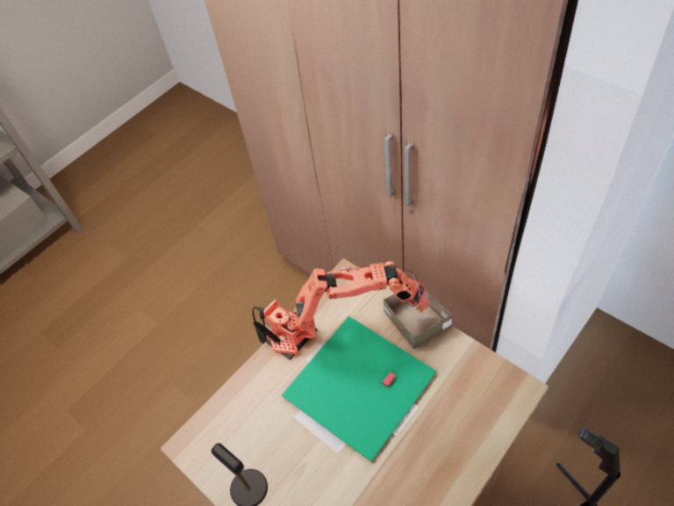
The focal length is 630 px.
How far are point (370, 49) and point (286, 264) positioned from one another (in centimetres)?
136.2

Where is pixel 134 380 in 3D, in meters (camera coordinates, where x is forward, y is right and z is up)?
(2.342, -0.748, -0.472)

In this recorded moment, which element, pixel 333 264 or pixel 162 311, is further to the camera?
pixel 162 311

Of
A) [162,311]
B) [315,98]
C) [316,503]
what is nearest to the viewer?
[316,503]

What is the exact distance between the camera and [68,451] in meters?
2.206

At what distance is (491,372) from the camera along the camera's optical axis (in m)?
1.439

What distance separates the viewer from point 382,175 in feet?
5.391

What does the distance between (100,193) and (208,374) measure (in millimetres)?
1124

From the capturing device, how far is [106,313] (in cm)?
253.2

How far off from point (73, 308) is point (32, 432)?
0.513m

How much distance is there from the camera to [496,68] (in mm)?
1153

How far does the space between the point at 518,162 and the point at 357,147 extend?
47.8 cm

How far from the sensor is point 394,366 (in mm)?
1458

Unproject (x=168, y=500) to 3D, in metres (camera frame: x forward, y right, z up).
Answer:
(2.074, -0.550, -0.809)

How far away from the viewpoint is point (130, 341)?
244.4 centimetres

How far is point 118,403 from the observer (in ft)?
7.528

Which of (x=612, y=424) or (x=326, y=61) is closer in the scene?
(x=326, y=61)
